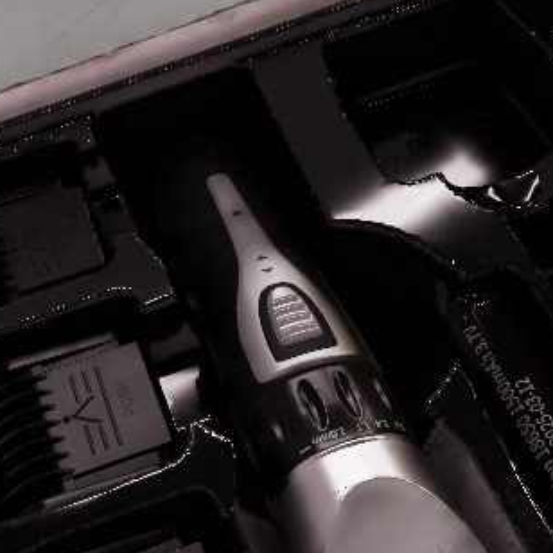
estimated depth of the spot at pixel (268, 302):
27.8 cm
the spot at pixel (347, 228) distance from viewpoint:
29.1 cm
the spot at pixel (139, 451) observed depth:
26.2 cm
